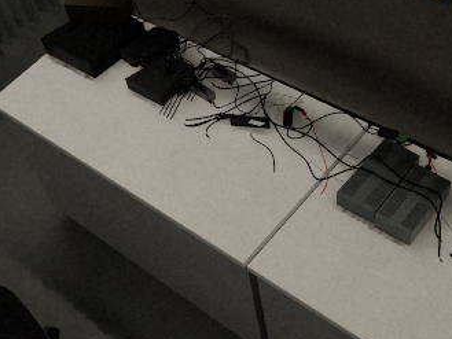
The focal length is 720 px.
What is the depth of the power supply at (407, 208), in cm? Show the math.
True span ~ 13.7 cm
Edges: (388, 234), (419, 194)
Apparent span = sqrt((419 - 388)**2 + (234 - 194)**2) = 51 px
Distance = focal length * true span / apparent span = 720 * 13.7 / 51 = 193.4 cm
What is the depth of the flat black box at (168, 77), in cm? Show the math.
True span ~ 21.0 cm
Edges: (138, 94), (192, 64)
Apparent span = sqrt((192 - 138)**2 + (94 - 64)**2) = 62 px
Distance = focal length * true span / apparent span = 720 * 21.0 / 62 = 243.9 cm
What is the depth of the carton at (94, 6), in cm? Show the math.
True span ~ 25.8 cm
Edges: (63, 5), (134, 8)
Apparent span = sqrt((134 - 63)**2 + (8 - 5)**2) = 71 px
Distance = focal length * true span / apparent span = 720 * 25.8 / 71 = 261.6 cm
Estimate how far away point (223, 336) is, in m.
2.697
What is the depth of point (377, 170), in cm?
203.3
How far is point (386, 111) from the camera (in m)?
2.216
